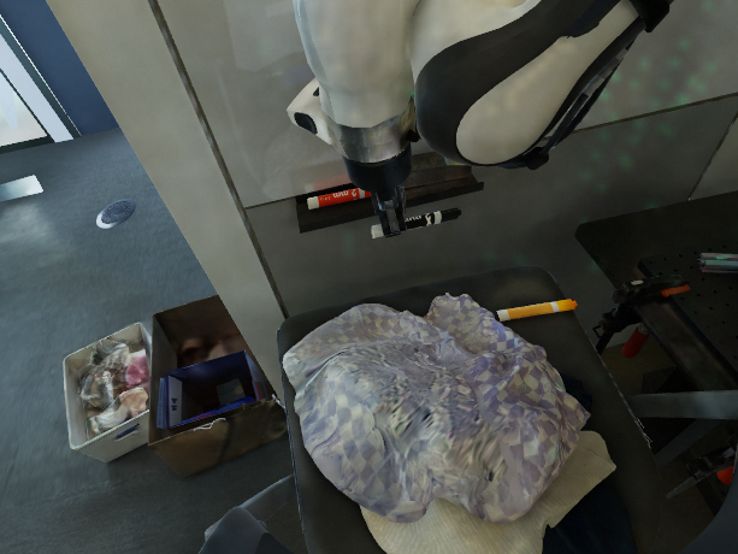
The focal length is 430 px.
Relative to the purple checkered clothing located at (389, 371), pixel (116, 404) is further back by 81 cm.
Looking through the camera, the red marker located at (318, 201) is about 71 cm away.
Between the orange marker located at (509, 314) and the black marker located at (444, 216), the one lying at greater depth is the orange marker.
Along the camera's viewing axis, pixel (461, 378) is 55 cm out.
Comparing pixel (52, 449) with pixel (452, 346), the object at greater depth is pixel (52, 449).
The camera sees pixel (653, 485) at a depth of 53 cm.
